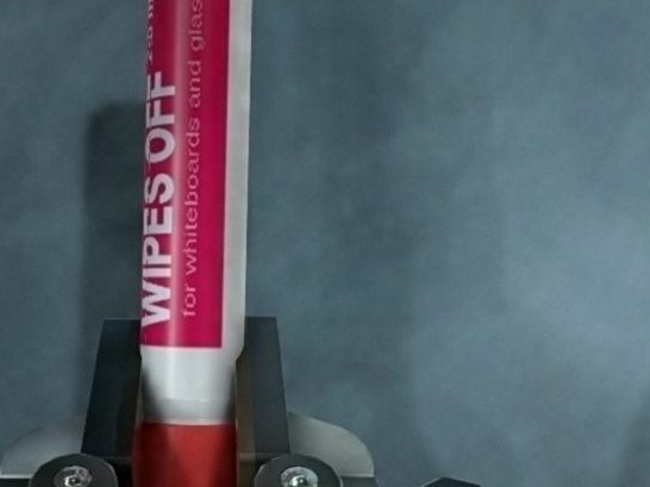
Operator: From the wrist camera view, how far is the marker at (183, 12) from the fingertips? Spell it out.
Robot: Six centimetres
